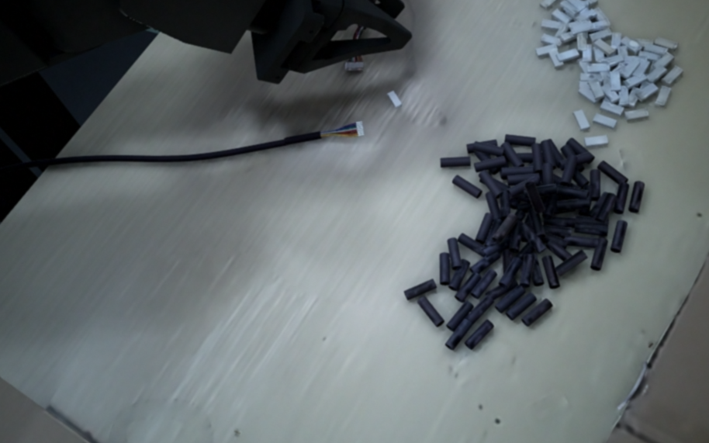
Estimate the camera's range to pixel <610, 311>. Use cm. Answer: 52.8 cm.
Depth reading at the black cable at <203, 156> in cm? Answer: 61.2 cm.
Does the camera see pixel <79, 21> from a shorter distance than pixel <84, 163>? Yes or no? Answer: Yes.
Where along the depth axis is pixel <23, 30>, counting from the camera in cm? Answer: 50.5 cm.
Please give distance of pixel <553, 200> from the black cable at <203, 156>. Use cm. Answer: 24.5 cm.
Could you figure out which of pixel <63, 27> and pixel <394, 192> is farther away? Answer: Pixel <394, 192>.
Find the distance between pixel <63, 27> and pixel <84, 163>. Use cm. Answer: 15.3 cm.
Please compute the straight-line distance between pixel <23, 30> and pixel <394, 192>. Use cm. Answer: 25.4 cm.
